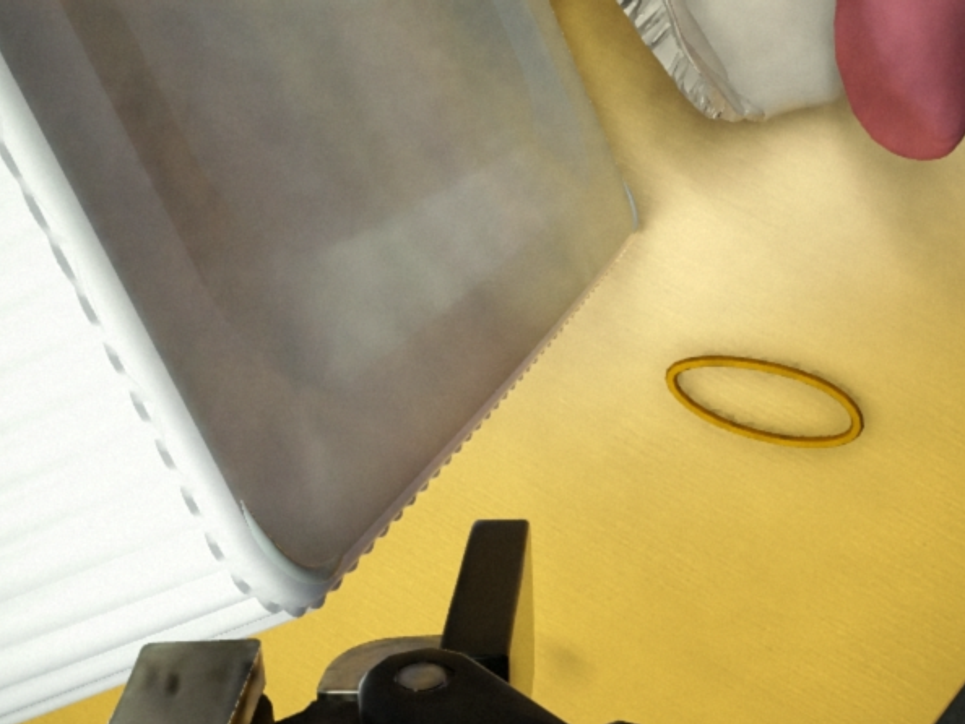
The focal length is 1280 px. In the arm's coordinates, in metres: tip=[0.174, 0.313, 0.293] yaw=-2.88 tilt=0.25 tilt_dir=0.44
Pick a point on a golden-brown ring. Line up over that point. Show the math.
Golden-brown ring: pixel (691, 403)
Where the gripper would land: (906, 207)
Error right in the picture ≈ -0.063 m
Error up in the picture ≈ -0.067 m
Picture right, in the arm's axes = (cos(yaw), sin(yaw)) = (cos(-2.88), sin(-2.88)) = (-0.966, -0.259)
Picture up, in the arm's axes = (-sin(yaw), cos(yaw)) = (0.259, -0.966)
Move = error right · picture right + error up · picture up = -0.063 · (-0.966, -0.259) + (-0.067) · (0.259, -0.966) = (0.044, 0.081) m
New position = tip + move = (0.174, 0.313) + (0.044, 0.081) = (0.218, 0.394) m
Length of the move = √(0.044² + 0.081²) = 0.092 m
Already lined up (within 0.02 m)? 0.092 ≥ 0.02, so no
